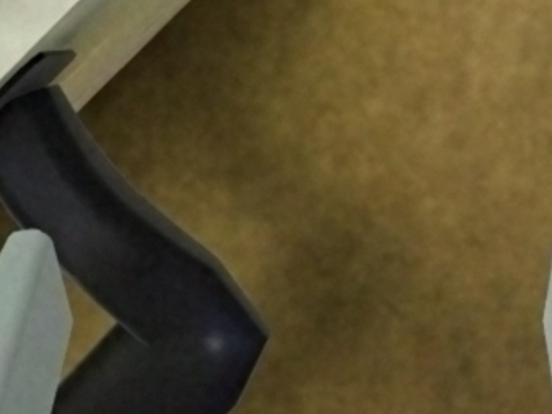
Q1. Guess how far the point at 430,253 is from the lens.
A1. I'd estimate 0.388 m.

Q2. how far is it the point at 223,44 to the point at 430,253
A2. Just about 0.102 m.

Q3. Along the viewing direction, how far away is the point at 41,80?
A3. I'd say 0.250 m.

